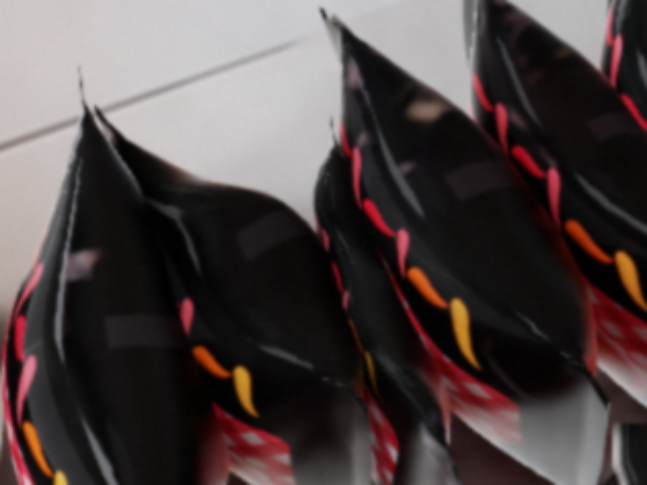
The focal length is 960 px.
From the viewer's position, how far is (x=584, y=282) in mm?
274

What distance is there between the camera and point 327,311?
0.284 metres

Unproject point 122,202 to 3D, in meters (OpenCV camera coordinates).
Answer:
(-0.058, -0.012, 0.299)

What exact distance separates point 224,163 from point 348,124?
0.137 meters

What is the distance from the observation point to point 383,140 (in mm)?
289

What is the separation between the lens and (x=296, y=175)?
1.367ft

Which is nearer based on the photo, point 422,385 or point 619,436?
point 619,436

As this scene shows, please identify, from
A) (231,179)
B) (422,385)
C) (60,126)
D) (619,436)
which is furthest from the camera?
(60,126)

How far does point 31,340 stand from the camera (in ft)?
0.956

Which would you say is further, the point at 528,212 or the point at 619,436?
the point at 528,212

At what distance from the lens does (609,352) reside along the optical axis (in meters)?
0.291

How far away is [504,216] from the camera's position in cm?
26.7

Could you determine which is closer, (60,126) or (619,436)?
(619,436)

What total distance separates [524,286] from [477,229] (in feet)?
0.082

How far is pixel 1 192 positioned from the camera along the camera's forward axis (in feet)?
1.459

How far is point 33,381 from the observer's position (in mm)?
288

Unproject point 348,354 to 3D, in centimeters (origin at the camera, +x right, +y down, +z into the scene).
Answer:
(0.7, 3.1, 27.1)

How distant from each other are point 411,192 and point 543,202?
4.0 cm

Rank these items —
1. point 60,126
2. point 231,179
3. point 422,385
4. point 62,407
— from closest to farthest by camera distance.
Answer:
point 422,385
point 62,407
point 231,179
point 60,126

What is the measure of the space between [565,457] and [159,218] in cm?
14.5

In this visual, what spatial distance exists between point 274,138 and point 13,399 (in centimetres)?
17.2

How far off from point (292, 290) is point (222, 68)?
190 mm

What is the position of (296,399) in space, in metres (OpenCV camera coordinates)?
(-0.007, 0.044, 0.276)
